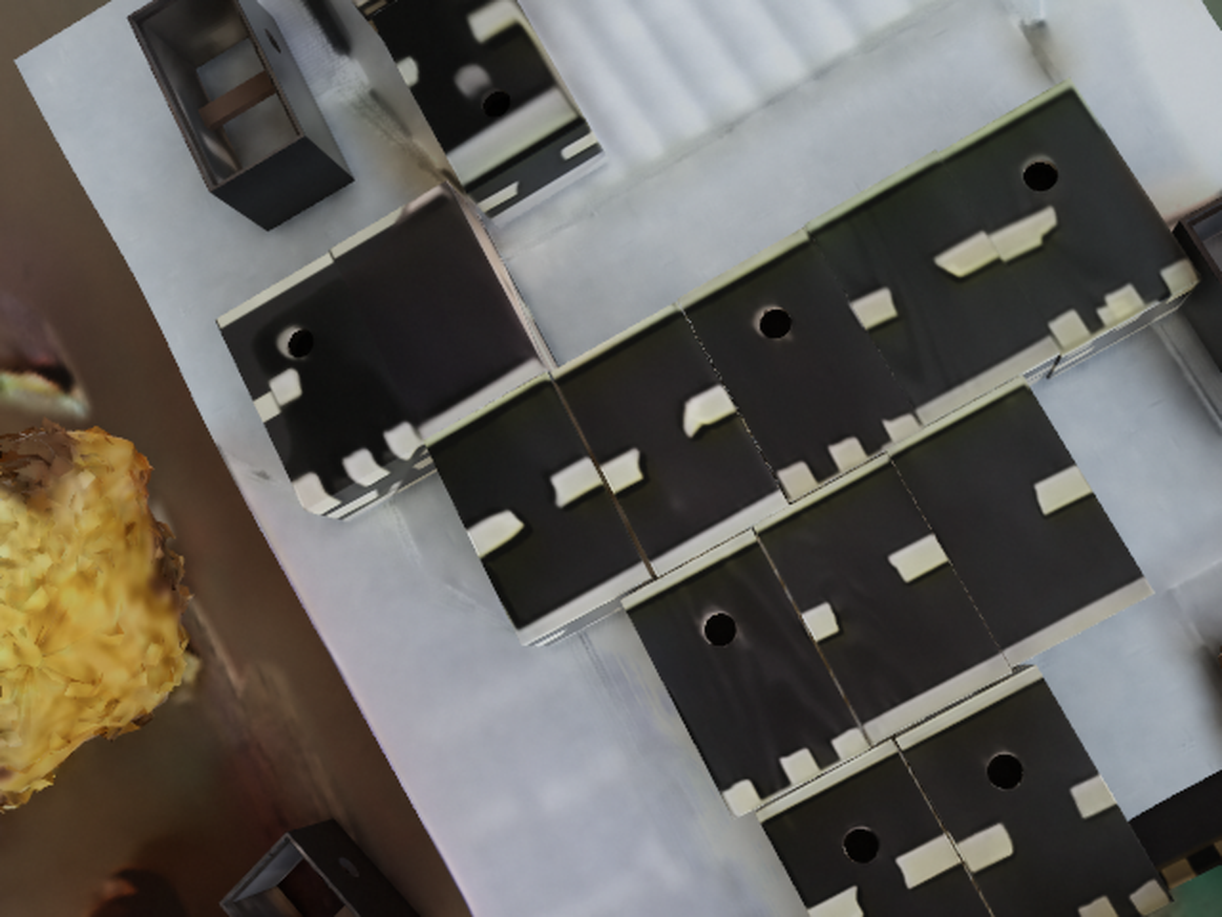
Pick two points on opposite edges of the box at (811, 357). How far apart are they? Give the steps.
Actual span ≈ 13.2 cm
Edges: (735, 401), (864, 328)
Span in the image = √((864 − 735)² + (401 − 328)²) = 148 px
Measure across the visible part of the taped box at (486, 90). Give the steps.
Actual span ≈ 13.3 cm
Edges: (429, 124), (549, 55)
Span in the image = √((549 − 429)² + (124 − 55)²) = 138 px
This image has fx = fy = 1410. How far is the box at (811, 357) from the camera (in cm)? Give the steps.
Distance = focal length × actual span / span in the image = 1410 × 13.2 / 148 = 125.8 cm
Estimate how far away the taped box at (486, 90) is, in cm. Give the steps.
Distance = focal length × actual span / span in the image = 1410 × 13.3 / 138 = 135.9 cm
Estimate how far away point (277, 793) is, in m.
1.683
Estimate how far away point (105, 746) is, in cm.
173.4
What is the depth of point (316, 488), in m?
1.334
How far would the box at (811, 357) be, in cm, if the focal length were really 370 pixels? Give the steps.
Distance = focal length × actual span / span in the image = 370 × 13.2 / 148 = 33.0 cm
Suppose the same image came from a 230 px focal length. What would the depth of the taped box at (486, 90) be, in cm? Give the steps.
Distance = focal length × actual span / span in the image = 230 × 13.3 / 138 = 22.2 cm
